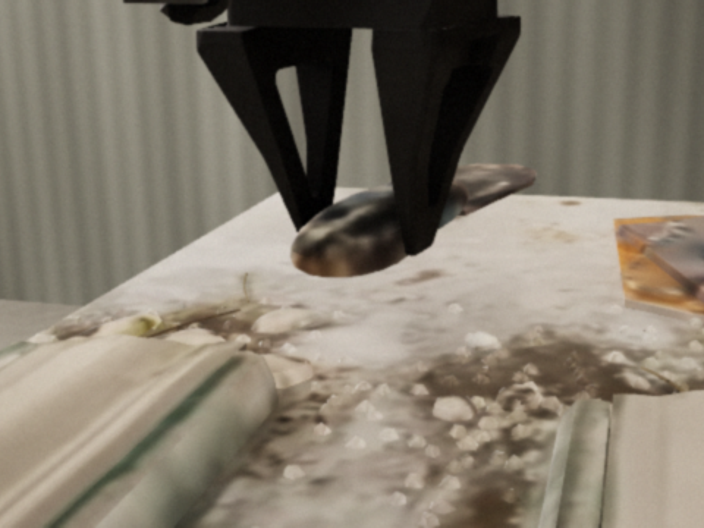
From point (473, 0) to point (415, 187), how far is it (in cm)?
5.7

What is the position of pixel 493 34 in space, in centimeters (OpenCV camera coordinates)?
(4.3, -6.9, 31.9)

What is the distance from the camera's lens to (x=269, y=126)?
1.089ft

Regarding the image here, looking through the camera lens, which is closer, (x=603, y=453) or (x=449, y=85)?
(x=603, y=453)

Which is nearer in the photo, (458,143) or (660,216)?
(458,143)

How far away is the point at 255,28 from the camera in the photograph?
32.2 centimetres

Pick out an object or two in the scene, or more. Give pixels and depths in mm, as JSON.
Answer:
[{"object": "orange sheet", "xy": [640, 273], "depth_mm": 505}, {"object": "long grey-green strip", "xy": [165, 458], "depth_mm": 296}]

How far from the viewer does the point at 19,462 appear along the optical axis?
0.980 feet

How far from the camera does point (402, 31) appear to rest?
289 mm

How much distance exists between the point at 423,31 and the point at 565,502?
0.430 feet

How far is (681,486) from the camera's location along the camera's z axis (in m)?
0.282

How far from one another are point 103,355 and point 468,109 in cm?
15.5

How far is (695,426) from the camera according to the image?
31.7cm

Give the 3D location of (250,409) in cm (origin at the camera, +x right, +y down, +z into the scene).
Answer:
(-3.4, 4.8, 34.9)

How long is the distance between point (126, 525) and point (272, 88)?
0.460 feet

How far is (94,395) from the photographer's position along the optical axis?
0.344 metres

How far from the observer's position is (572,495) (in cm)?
28.1

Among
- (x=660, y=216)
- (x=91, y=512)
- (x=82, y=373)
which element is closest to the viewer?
(x=91, y=512)
